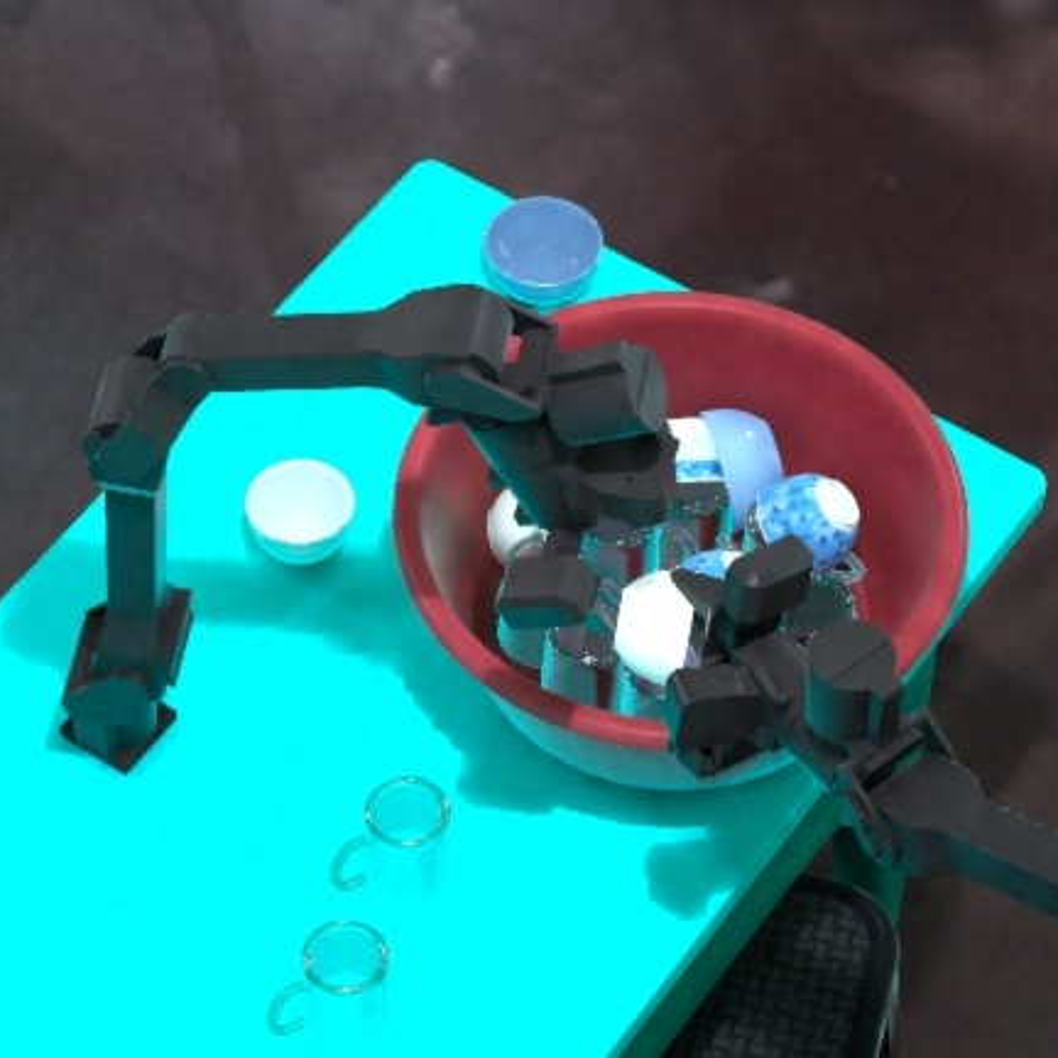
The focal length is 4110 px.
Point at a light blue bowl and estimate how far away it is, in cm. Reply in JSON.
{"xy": [535, 241], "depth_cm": 334.0}
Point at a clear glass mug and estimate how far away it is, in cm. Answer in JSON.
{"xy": [356, 1015], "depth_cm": 285.3}
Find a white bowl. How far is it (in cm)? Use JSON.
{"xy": [652, 655], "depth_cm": 278.9}
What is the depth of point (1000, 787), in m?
3.845
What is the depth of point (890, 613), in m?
3.069
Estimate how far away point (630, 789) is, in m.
3.022
